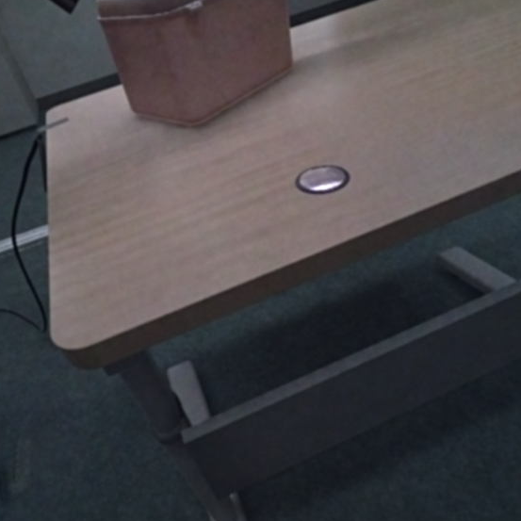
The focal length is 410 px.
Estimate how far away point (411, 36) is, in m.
0.601
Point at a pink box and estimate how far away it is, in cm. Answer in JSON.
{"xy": [174, 25], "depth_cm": 44.4}
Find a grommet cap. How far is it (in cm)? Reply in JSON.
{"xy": [318, 180], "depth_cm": 35.9}
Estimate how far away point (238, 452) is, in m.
0.450
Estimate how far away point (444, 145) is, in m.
0.365
